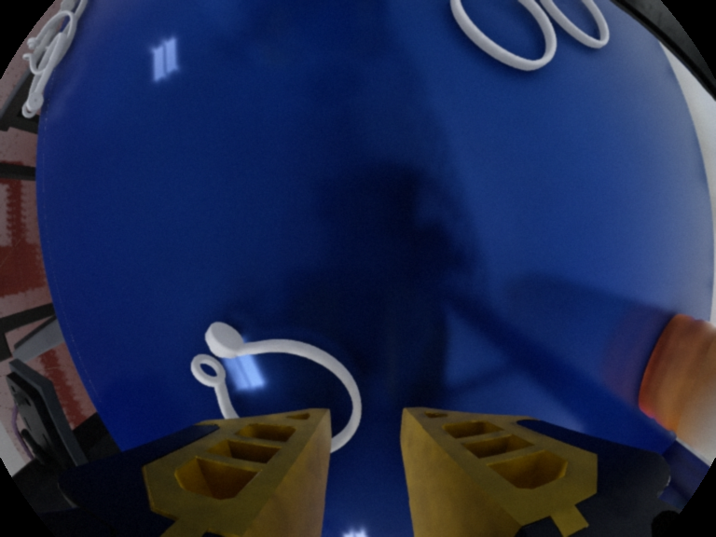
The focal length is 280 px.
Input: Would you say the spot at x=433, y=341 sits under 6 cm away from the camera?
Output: No.
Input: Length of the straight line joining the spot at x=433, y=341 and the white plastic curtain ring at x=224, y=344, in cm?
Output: Approx. 6.0 cm.
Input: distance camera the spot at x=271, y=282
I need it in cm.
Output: Approx. 7.8 cm.
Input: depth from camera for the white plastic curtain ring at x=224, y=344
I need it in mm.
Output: Approx. 68 mm.
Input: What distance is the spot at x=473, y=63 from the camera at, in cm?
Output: Approx. 6.9 cm.
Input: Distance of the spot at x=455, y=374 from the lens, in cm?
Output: Approx. 8.2 cm.
